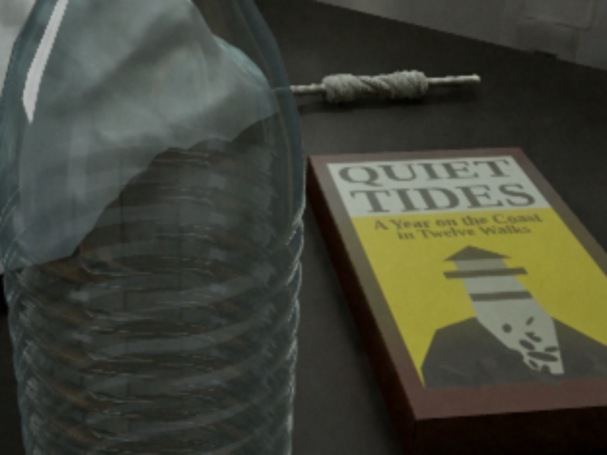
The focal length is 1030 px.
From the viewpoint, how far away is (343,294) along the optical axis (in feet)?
1.371

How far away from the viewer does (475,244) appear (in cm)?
41.8

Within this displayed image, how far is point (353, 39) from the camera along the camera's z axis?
0.684 metres

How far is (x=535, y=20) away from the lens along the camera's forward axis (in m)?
1.043

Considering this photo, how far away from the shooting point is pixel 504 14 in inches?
41.66

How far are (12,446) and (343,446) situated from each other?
0.108 metres

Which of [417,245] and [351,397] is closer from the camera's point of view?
[351,397]

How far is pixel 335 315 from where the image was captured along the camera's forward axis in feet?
1.327

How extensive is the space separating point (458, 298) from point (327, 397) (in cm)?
6.2

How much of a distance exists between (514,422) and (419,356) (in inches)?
1.53

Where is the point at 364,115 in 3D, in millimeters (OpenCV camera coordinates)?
(34, -62, 576)

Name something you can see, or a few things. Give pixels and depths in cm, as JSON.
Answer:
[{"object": "yellow book", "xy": [479, 277], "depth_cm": 39.6}]

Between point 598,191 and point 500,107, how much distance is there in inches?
4.09

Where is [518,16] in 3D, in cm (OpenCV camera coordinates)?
(21.4, -21.0, 105.1)

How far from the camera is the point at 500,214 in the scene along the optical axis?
0.440m

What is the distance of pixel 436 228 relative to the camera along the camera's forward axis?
0.427 metres

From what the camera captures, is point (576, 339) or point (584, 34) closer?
point (576, 339)

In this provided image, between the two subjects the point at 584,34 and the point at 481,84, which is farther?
the point at 584,34
